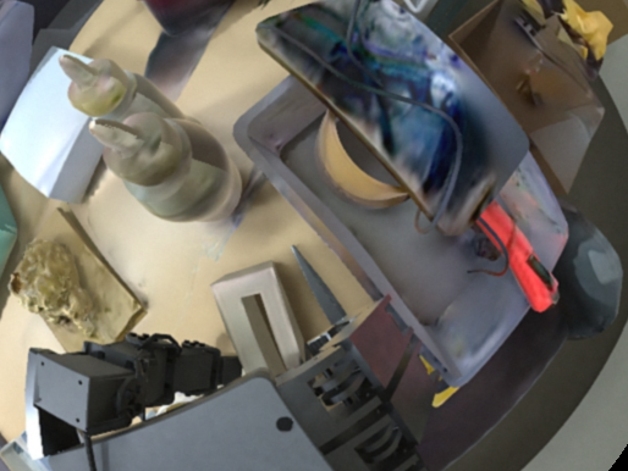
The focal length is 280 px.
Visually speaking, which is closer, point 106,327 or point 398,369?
point 398,369

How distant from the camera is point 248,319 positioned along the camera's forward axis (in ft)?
0.554

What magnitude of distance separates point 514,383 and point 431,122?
0.585 m

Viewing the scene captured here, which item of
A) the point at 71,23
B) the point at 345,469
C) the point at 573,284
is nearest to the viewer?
the point at 345,469

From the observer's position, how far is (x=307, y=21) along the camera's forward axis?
12.8cm

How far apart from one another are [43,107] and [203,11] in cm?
18.3

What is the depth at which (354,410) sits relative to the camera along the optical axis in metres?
0.078

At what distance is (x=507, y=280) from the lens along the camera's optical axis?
0.203 m

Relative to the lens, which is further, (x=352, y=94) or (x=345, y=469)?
(x=352, y=94)

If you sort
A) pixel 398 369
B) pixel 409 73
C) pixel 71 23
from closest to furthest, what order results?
pixel 398 369 → pixel 409 73 → pixel 71 23

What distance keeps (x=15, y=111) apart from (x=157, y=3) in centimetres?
19.2

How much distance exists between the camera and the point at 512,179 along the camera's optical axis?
0.204 meters

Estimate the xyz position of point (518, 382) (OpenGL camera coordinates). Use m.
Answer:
(0.435, -0.309, -0.422)

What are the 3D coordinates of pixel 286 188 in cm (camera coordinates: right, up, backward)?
(-1.5, 2.7, -15.6)

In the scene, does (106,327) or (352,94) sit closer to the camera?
(352,94)

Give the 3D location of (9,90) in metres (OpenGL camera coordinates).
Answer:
(-0.304, 0.144, -0.128)

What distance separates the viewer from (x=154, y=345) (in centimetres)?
11.8

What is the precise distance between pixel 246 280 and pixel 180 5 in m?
0.240

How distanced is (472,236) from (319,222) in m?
0.162

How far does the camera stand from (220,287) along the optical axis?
6.53 inches

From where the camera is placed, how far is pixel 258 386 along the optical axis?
0.245 feet

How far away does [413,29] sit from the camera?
14.0cm

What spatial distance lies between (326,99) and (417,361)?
138 millimetres
